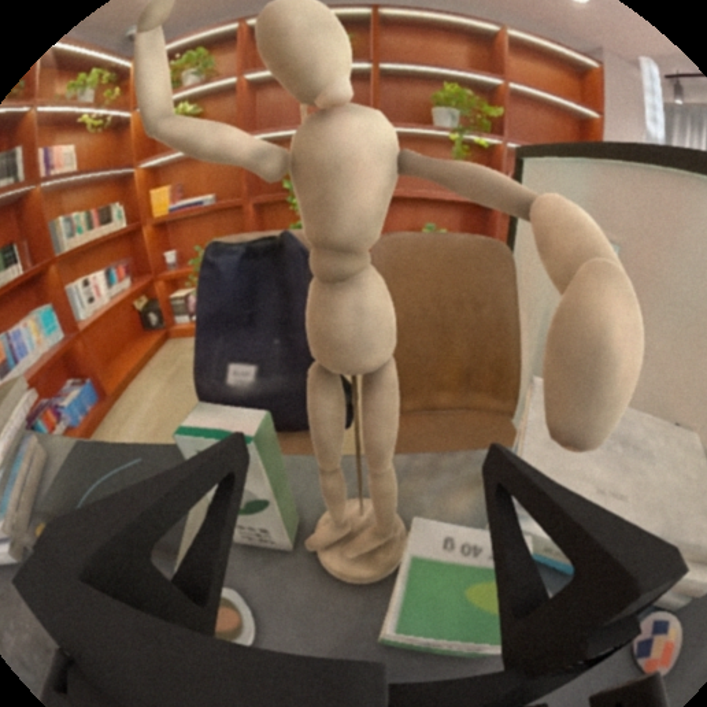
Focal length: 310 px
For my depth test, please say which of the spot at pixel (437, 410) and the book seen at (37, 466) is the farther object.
The spot at pixel (437, 410).
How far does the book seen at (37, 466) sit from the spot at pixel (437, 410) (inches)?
~36.1 in.
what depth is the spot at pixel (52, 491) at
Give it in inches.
~8.4 in.
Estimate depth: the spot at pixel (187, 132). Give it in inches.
~3.3 in.
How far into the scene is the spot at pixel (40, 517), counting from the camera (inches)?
~7.1 in.
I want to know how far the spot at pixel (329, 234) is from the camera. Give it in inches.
~4.0 in.
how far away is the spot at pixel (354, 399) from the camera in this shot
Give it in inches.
~6.4 in.
